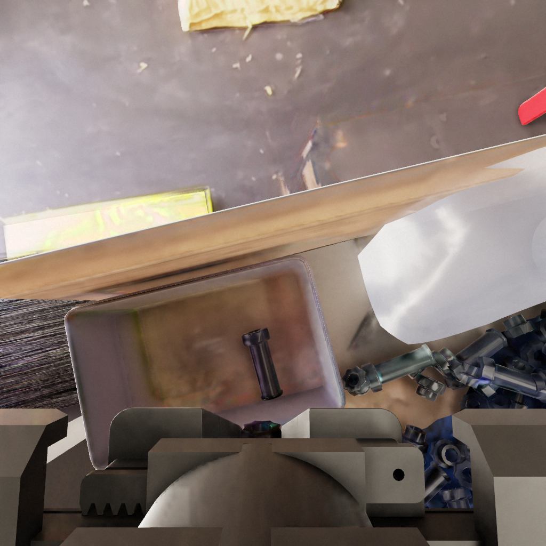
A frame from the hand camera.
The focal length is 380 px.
**Depth-wise, which is further back, the spot at 243,404 or the spot at 208,7?
Options: the spot at 243,404 | the spot at 208,7**
the spot at 208,7

**How much distance separates the camera from the red slab at 530,109?
Options: 1058 millimeters | 2102 millimeters | 533 millimeters | 4174 millimeters**
1058 millimeters

**Need depth of the spot at 284,509 from the camera.
Options: 60 millimeters | 121 millimeters**
60 millimeters

**I'd like the distance from the camera to the spot at 128,331.
Options: 137 millimeters | 273 millimeters**
273 millimeters

**The spot at 97,237 is how far from the camera?
Options: 1060 millimeters | 702 millimeters**
1060 millimeters

**I'd like the distance from the camera to the spot at 138,216.
Options: 676 millimeters | 1057 millimeters**
1057 millimeters

